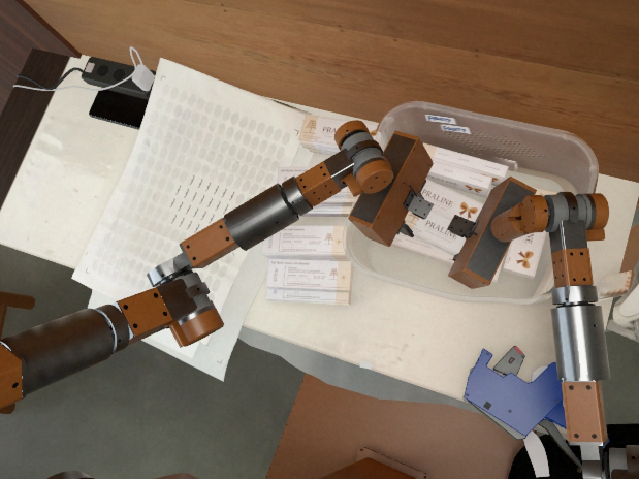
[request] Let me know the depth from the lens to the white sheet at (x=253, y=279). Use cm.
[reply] 117 cm.
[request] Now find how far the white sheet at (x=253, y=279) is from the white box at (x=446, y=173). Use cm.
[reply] 40 cm.
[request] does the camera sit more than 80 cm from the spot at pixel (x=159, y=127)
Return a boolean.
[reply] True
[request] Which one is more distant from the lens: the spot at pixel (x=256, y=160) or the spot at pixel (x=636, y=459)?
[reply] The spot at pixel (x=256, y=160).
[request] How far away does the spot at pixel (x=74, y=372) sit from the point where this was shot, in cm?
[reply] 71 cm.
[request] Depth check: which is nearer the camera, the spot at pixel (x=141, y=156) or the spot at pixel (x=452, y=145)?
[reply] The spot at pixel (x=452, y=145).
